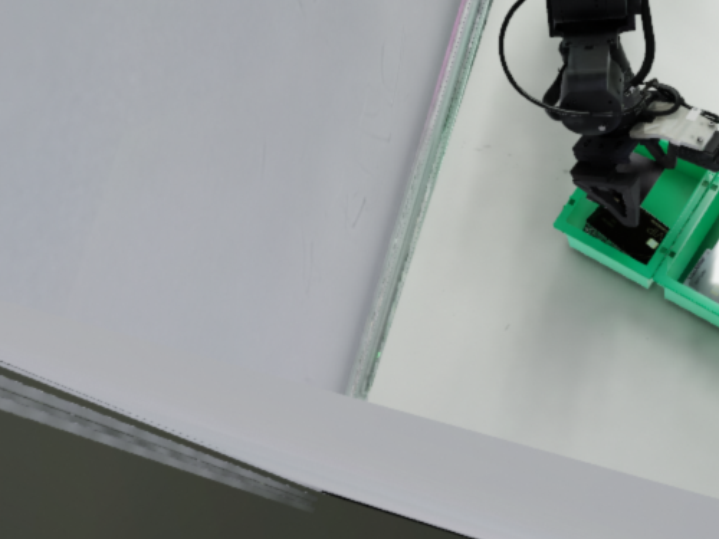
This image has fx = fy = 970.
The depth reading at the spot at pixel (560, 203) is 46.7 in.
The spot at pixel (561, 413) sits 43.7 in from the camera.
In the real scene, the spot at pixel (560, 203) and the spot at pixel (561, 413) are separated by 9.9 in, point to point.
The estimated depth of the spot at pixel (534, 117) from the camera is 48.5 in.
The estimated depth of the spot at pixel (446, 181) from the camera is 48.8 in.
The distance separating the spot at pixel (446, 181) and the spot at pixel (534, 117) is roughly 5.5 in.
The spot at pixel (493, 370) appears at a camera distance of 45.1 in.
